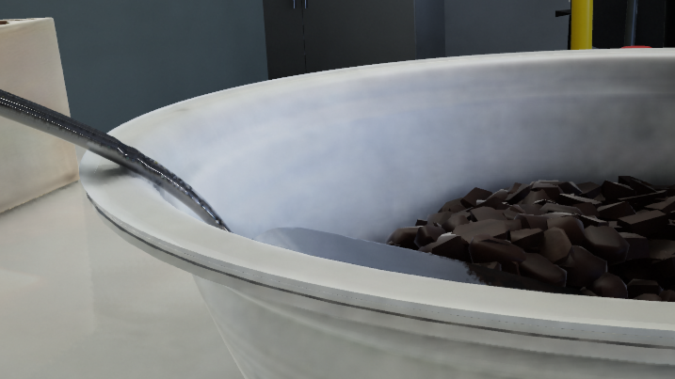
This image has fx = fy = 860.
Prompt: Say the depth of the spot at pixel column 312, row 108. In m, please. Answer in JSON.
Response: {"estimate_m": 0.172}

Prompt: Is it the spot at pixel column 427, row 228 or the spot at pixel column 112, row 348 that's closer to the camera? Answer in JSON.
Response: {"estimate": "spot at pixel column 427, row 228"}

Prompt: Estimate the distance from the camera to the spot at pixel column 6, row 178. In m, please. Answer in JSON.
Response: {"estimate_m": 0.300}

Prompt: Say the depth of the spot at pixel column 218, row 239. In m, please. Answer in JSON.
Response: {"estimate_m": 0.076}

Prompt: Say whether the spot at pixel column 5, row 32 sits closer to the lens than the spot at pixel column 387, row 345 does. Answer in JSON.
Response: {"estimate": false}

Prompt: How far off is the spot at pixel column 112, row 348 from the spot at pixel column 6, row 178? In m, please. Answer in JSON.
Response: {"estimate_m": 0.135}

